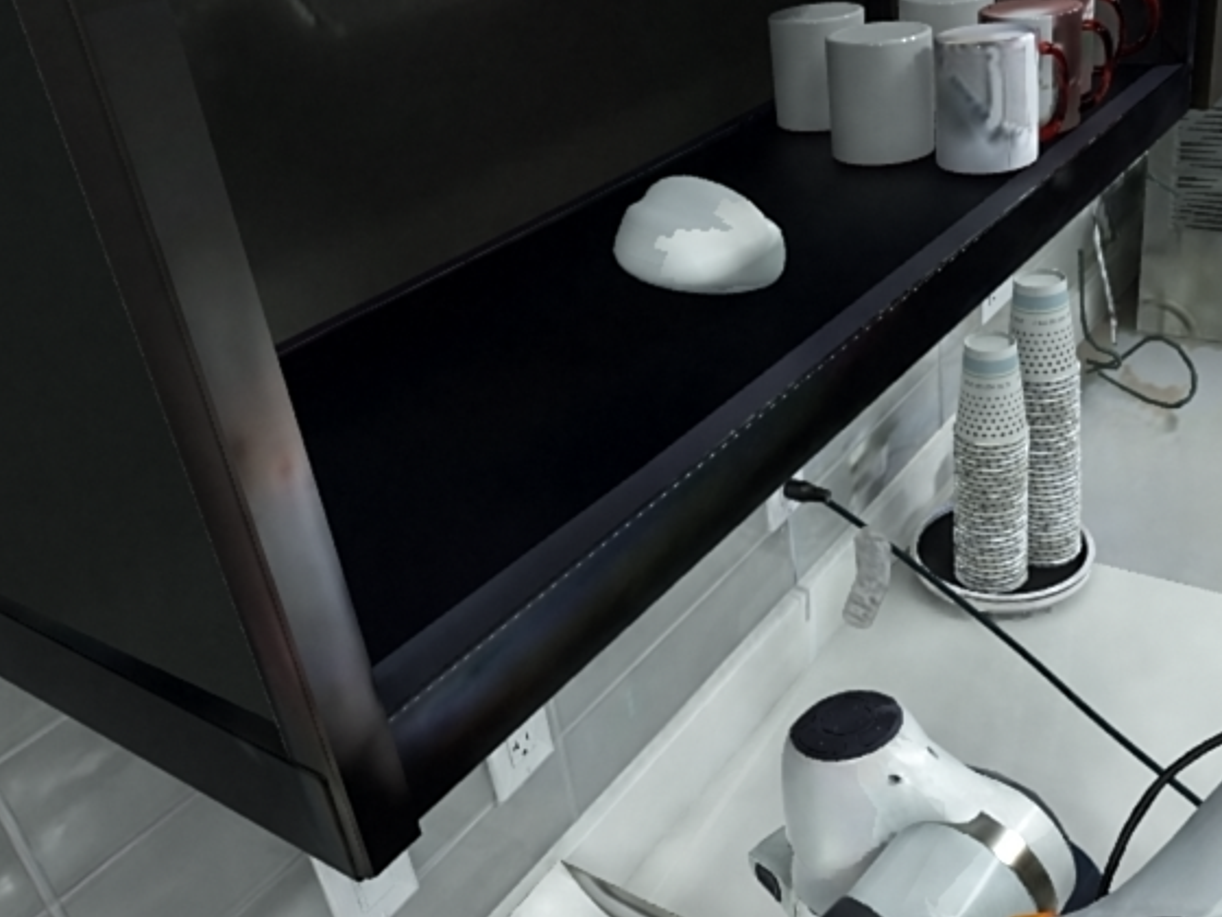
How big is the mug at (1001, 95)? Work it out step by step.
Actual span ~ 11.3 cm
Edges: (999, 24), (1004, 174)
Apparent span = sqrt((1004 - 999)**2 + (174 - 24)**2) = 150 px
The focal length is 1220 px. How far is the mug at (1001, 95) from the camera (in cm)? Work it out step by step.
Distance = focal length * actual span / apparent span = 1220 * 11.3 / 150 = 91.9 cm
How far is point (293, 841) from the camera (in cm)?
45.1
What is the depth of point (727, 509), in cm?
59.1
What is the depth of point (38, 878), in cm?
68.5
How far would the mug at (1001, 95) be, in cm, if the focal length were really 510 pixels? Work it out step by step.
Distance = focal length * actual span / apparent span = 510 * 11.3 / 150 = 38.4 cm
